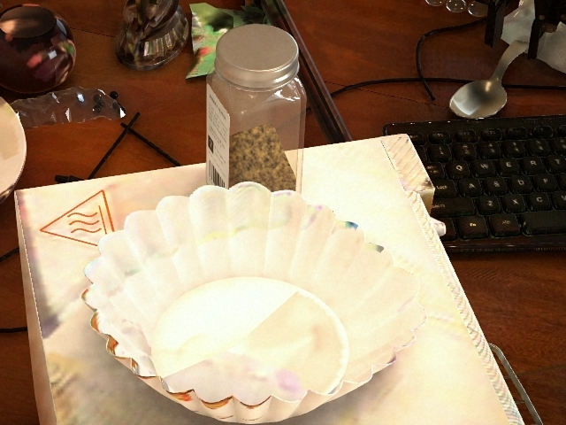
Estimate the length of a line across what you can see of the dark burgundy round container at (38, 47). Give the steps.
Physical span ~ 7.1 cm
Edges: (38, 4), (38, 92)
Apparent span = 92 - 4 = 88 px
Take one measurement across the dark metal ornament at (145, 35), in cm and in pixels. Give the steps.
Physical span ~ 6.1 cm
Edges: (116, 35), (188, 35)
Apparent span = 188 - 116 = 72 px
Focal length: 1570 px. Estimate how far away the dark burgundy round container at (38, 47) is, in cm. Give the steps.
Distance = focal length * physical span / apparent span = 1570 * 7.1 / 88 = 126.7 cm
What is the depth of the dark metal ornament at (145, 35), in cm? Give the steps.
Distance = focal length * physical span / apparent span = 1570 * 6.1 / 72 = 133.0 cm
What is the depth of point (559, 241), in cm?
113.2
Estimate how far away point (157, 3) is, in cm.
126.8
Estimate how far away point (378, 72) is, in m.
1.291
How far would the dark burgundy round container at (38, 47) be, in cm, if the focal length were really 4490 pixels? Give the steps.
Distance = focal length * physical span / apparent span = 4490 * 7.1 / 88 = 362.3 cm
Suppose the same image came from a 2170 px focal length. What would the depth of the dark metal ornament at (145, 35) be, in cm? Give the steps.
Distance = focal length * physical span / apparent span = 2170 * 6.1 / 72 = 183.8 cm
